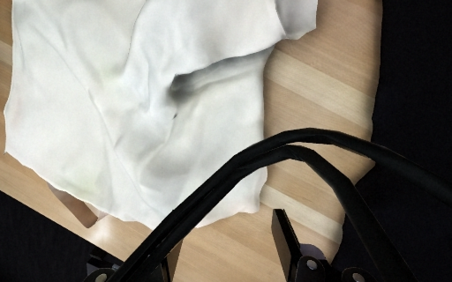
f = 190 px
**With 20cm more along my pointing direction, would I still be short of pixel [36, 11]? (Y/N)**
N

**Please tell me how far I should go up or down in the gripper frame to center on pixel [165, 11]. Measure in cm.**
14.4cm up

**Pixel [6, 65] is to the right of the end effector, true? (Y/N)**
N

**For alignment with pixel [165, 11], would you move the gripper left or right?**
Left

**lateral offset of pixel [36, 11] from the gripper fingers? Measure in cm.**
18.7cm left

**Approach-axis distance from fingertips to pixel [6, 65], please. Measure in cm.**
Around 15.3cm

